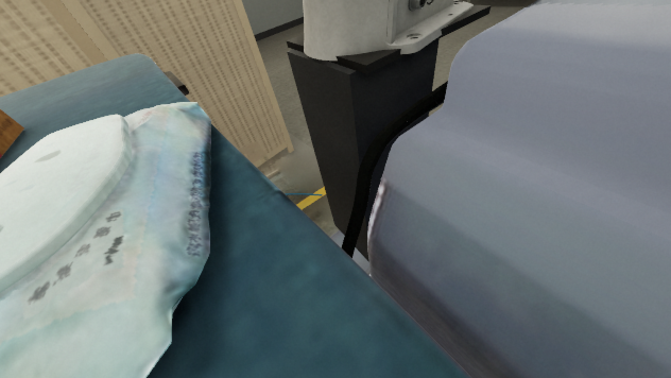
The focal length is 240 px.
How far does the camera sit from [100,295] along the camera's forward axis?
3.21 inches

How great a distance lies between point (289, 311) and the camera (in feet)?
0.312

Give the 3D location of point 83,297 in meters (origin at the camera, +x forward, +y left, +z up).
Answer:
(0.081, 0.086, -0.037)

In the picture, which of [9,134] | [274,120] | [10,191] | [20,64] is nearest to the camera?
[10,191]

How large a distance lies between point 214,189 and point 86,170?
0.195 feet

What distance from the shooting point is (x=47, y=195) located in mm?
105

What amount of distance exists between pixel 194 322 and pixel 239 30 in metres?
1.110

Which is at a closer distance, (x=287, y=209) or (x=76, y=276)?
(x=76, y=276)

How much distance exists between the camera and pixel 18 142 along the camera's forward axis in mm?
248

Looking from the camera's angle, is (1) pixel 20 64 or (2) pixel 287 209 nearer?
(2) pixel 287 209

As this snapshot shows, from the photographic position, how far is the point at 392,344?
0.275 feet

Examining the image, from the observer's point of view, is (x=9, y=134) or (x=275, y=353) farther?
(x=9, y=134)

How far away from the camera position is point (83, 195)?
0.330 feet

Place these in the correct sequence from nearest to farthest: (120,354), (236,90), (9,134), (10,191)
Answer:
(120,354)
(10,191)
(9,134)
(236,90)

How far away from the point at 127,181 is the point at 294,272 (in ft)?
0.317

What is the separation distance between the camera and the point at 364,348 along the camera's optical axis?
0.276 ft

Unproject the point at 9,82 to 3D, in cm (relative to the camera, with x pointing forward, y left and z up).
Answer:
(58.6, 86.7, 28.5)

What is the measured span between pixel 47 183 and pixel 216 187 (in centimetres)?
7.5

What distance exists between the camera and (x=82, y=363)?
0.074 m

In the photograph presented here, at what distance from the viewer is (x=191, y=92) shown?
34.83 inches

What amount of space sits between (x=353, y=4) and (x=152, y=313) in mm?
273

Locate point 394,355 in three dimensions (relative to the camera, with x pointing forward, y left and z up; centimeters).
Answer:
(8.2, -1.9, -5.4)

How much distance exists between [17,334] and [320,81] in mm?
294
